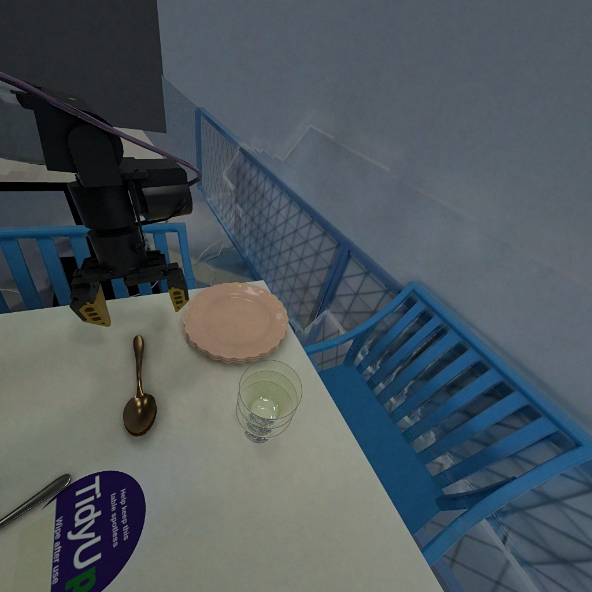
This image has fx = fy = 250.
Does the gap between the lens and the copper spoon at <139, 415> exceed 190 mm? Yes.
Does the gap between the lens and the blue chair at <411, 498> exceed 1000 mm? No.
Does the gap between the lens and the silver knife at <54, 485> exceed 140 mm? Yes.
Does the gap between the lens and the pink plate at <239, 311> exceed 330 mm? Yes.
